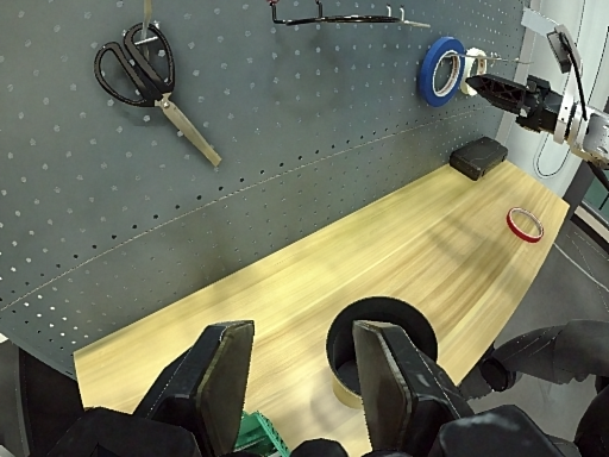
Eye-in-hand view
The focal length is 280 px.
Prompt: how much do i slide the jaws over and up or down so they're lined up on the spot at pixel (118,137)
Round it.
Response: left: 15 cm, then up: 9 cm

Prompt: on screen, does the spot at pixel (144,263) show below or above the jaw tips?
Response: above

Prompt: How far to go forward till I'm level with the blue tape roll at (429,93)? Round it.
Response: around 30 cm

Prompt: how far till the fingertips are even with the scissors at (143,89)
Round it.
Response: around 8 cm

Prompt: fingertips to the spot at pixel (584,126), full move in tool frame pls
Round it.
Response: right: 28 cm, then up: 12 cm, then forward: 10 cm

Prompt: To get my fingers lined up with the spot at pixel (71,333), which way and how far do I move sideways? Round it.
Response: left: 31 cm

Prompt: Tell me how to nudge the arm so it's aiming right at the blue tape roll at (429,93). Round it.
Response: right: 19 cm, then up: 19 cm

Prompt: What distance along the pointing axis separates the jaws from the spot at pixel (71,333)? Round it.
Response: around 15 cm

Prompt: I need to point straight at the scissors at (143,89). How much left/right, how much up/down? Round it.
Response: left: 11 cm, then up: 12 cm

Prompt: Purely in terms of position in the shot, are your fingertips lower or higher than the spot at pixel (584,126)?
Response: lower

